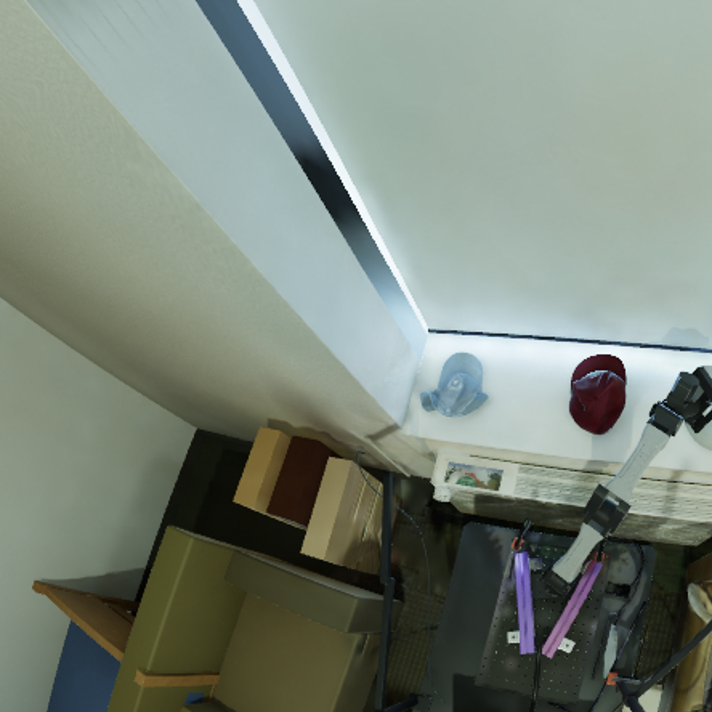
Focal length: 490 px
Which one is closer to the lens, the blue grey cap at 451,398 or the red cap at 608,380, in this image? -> the red cap
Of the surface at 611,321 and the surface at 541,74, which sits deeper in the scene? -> the surface at 611,321
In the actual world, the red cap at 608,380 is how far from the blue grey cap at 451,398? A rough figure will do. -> 0.5 m
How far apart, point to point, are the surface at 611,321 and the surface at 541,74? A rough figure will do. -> 0.8 m
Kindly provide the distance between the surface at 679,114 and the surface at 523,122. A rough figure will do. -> 0.3 m
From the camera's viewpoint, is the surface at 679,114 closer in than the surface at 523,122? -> yes
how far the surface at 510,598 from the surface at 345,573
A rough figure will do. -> 1.2 m
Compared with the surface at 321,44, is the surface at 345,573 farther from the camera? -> yes
